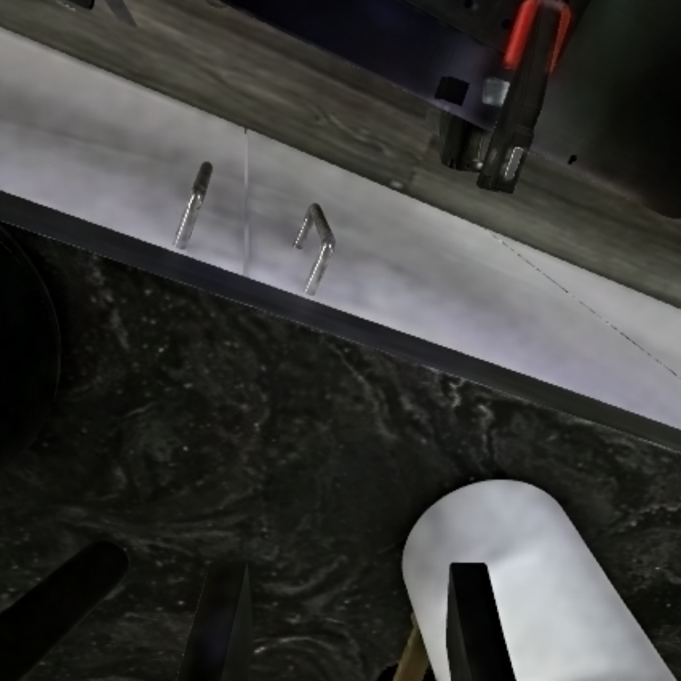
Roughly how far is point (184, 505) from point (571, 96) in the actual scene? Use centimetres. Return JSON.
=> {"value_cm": 32.9}
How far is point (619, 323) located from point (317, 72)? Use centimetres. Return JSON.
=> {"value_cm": 61.3}
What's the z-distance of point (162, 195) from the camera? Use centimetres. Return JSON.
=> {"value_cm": 46.7}
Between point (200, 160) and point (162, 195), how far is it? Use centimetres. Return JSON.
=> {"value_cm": 19.7}
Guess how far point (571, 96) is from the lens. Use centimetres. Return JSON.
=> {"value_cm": 41.0}
